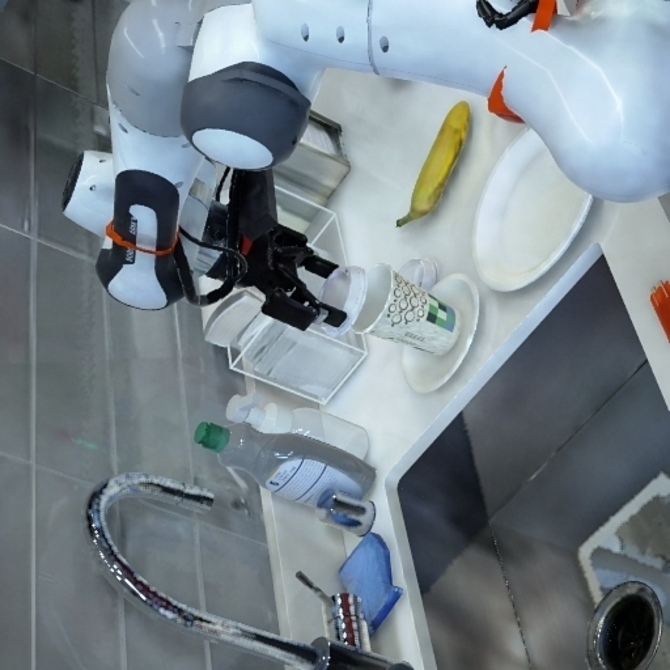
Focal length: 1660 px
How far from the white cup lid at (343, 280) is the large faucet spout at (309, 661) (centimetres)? ~45 cm
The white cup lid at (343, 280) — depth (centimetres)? ~193 cm
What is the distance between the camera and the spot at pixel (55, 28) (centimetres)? ~256 cm
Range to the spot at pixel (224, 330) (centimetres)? ~208 cm
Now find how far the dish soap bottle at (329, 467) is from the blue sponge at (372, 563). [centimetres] ~13 cm
